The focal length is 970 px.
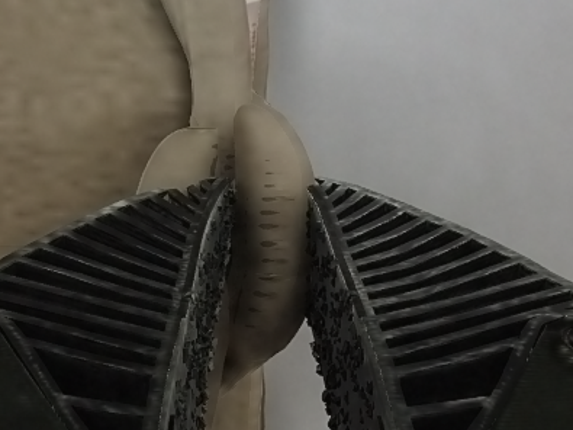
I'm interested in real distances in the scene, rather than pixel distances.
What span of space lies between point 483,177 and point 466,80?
0.075 feet

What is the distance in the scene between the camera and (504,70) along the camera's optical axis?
228mm

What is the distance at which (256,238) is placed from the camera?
0.453ft

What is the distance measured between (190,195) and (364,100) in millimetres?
101

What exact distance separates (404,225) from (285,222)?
18mm

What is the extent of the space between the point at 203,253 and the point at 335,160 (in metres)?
0.11

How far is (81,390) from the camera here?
3.82 inches

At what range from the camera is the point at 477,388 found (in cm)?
10.0

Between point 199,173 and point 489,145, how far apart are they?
10.8 cm

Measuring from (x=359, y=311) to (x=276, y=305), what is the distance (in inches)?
1.37

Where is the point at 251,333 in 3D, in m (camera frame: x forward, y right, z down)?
(0.138, -0.005, 0.017)

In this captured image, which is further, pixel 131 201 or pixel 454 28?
pixel 454 28

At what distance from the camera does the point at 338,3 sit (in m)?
0.23

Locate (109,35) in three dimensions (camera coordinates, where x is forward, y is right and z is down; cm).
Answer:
(15.2, -2.8, -2.8)

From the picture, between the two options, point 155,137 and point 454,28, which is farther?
point 454,28

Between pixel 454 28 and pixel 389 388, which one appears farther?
pixel 454 28

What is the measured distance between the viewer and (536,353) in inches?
3.85

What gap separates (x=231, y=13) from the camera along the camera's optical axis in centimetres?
14.8

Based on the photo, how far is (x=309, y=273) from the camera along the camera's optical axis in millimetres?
137

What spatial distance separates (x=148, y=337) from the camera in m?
0.10

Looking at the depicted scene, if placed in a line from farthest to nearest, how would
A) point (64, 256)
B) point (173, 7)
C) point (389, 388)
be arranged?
point (173, 7) → point (64, 256) → point (389, 388)

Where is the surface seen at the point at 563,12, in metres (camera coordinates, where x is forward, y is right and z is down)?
(0.230, 0.065, -0.047)

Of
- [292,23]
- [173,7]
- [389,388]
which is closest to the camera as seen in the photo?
[389,388]
